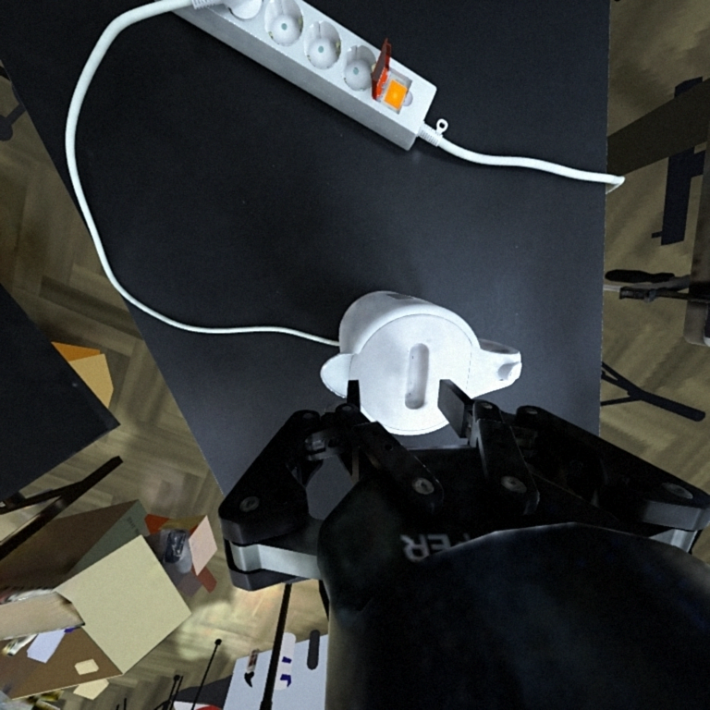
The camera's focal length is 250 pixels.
How far left or right should I steer the arm to line up with the white kettle power cord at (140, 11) in cm? Roughly is fine. Use a full sentence.
Compared with the fingertips, the white kettle power cord sits off to the side by 22 centimetres left.
What lateral correction lines the TCP up with the white power strip at (321, 55) in cm? Roughly is fine. Use a full sentence.
The TCP must translate sideways to align with the white power strip at (321, 55), by 6 centimetres left.
Aligning with the spot at (345, 481). Lateral correction? Vertical correction in cm? Roughly is fine. Use a full sentence.
In the wrist camera view, aligning the jaws with the spot at (345, 481) takes a move of 4 centimetres left and 28 centimetres down.
Say the move that gets the fingers lined up with the power strip cable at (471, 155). Use cm. Roughly is fine. Use a full sentence.
Aiming the tool tip at the power strip cable without moving forward requires 12 centimetres right and 22 centimetres up.
